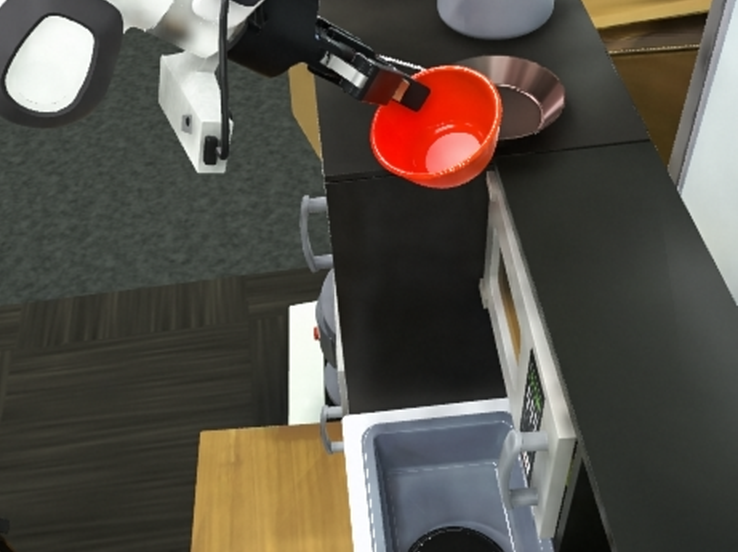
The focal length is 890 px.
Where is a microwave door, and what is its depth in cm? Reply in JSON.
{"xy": [508, 311], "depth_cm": 79.5}
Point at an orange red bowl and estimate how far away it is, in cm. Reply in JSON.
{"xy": [442, 148], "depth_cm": 72.4}
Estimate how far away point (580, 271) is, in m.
0.674
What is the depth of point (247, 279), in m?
2.409
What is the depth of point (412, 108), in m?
0.712
